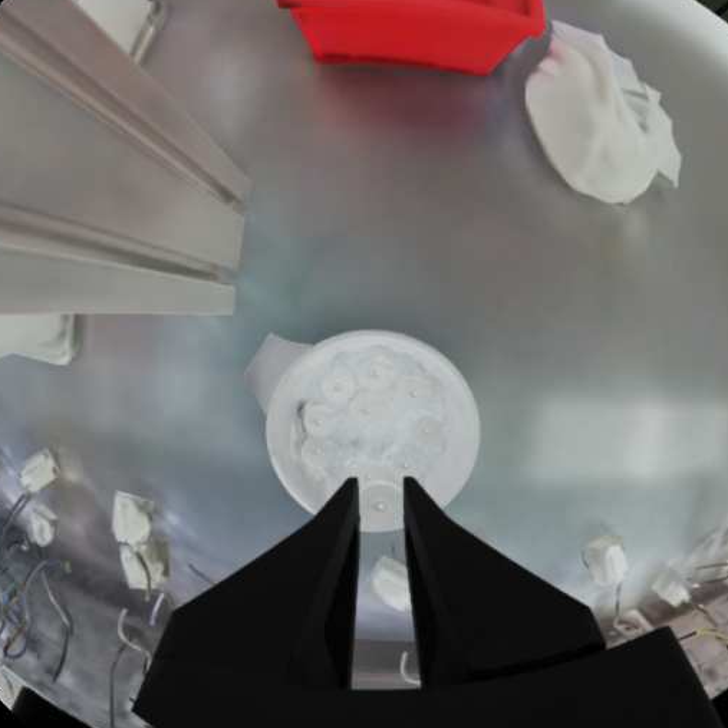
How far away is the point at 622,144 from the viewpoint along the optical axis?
128 millimetres

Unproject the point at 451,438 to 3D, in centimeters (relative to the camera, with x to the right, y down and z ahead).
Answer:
(4.3, 3.7, 17.3)

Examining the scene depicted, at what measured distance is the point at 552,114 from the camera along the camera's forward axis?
14.7 cm

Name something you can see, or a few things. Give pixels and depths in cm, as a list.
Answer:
- white plastic gear [376,503]: 10.7 cm
- white crumpled tissue [621,137]: 12.7 cm

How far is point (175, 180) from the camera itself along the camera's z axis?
4.56 inches

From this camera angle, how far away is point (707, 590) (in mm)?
201

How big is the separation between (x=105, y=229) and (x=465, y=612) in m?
0.13

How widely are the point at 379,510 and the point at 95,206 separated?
12.6 centimetres

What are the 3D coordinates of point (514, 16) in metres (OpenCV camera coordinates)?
(0.066, -0.162, 0.102)

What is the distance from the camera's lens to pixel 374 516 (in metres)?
0.11

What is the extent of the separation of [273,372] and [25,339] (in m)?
0.18

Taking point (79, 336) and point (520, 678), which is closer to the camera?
point (520, 678)

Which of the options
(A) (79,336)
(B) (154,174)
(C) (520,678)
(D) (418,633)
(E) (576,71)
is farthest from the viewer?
(A) (79,336)

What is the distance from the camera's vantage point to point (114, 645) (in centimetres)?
17.1

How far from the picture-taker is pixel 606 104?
0.412 feet

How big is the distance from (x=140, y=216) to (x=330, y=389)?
0.11 metres

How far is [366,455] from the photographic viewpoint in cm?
17.9

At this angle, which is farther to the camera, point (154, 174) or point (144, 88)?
point (154, 174)
